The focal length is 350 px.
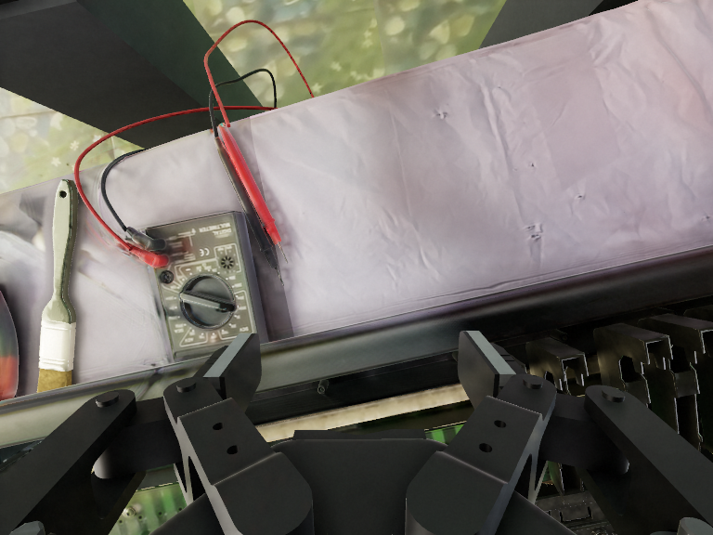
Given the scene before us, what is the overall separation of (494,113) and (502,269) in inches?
4.40

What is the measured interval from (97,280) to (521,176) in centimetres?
32.4

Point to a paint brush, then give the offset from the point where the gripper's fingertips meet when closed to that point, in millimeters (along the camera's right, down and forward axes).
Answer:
(59,367), offset (-225, 41, 115)

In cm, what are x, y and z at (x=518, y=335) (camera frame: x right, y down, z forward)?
(10.0, 4.2, 21.6)

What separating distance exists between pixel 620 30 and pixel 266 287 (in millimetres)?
308

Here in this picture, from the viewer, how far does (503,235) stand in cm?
25.5

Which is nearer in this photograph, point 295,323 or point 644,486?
point 644,486

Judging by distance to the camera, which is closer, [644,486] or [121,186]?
[644,486]

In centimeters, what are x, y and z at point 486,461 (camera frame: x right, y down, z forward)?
(2.4, 3.6, 6.5)

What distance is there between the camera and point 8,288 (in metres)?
0.268

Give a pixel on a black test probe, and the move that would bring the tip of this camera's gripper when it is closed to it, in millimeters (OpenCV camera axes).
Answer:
(233, 171), offset (-90, -104, 103)

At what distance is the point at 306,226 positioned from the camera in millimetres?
258

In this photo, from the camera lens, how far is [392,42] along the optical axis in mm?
793

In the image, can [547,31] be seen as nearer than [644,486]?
No

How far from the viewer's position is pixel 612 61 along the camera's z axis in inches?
9.66

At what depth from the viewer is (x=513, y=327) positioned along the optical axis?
216 mm

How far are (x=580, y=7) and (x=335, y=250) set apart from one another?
446 millimetres

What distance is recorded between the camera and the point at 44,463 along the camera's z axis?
0.237 feet

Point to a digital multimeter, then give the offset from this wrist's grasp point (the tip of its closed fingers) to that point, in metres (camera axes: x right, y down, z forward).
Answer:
(205,282), offset (-0.107, -0.024, 0.097)

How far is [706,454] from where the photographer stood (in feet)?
0.821
